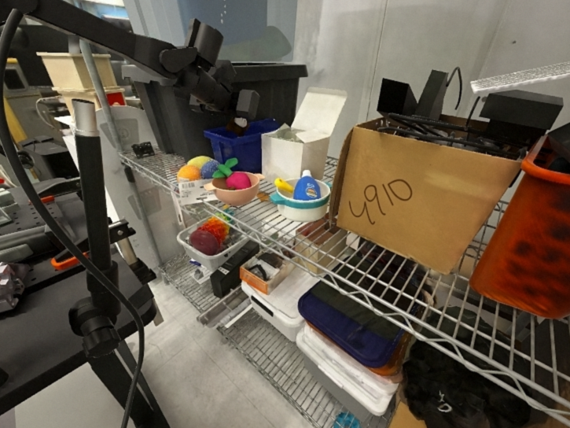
[INFO] depth of the surface at x=377, y=224: 0.462 m.
[INFO] line length the surface at x=511, y=65 to the pink plush at x=237, y=178: 1.145 m.
[INFO] distance the surface at x=117, y=422 to the surface at x=377, y=224: 1.077 m.
[INFO] estimated 3D distance, the surface at x=485, y=208 to the surface at x=249, y=148: 0.564 m.
[INFO] proximity winner the pink plush at x=237, y=178 vs the surface at x=389, y=319: The surface at x=389, y=319.
[INFO] distance from camera to the surface at x=117, y=422: 0.820 m.
